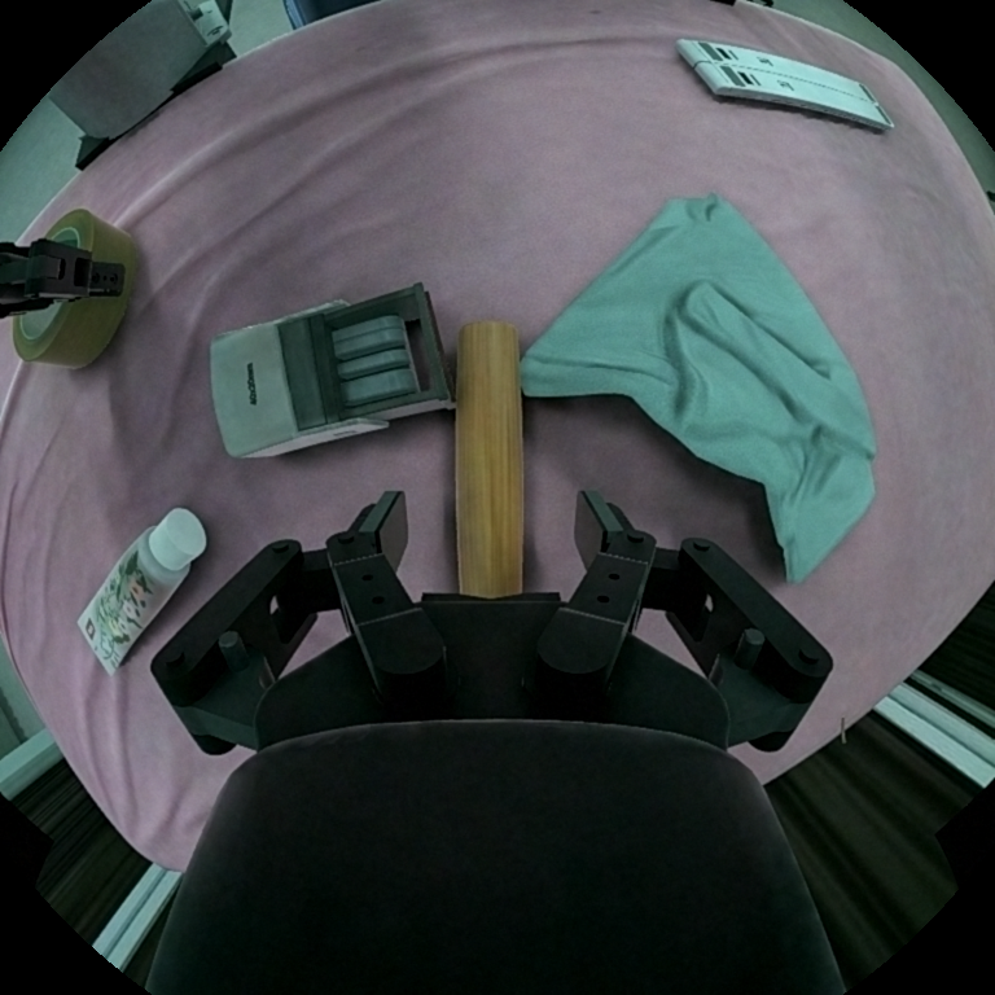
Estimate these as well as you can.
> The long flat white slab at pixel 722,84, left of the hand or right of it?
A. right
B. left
A
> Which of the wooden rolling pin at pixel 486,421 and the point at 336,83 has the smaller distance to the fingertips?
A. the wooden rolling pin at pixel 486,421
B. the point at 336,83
A
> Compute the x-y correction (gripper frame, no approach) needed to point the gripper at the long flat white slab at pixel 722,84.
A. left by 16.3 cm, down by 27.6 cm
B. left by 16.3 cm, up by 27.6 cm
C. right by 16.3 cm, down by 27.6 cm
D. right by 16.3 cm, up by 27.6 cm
D
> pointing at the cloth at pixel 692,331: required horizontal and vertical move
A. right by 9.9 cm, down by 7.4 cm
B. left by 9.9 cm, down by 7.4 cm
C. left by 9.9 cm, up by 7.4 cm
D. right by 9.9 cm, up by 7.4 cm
D
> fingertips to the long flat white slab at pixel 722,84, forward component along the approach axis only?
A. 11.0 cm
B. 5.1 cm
A
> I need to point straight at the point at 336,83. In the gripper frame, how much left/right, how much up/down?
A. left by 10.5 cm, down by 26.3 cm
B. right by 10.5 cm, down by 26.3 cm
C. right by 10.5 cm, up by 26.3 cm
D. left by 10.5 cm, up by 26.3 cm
D
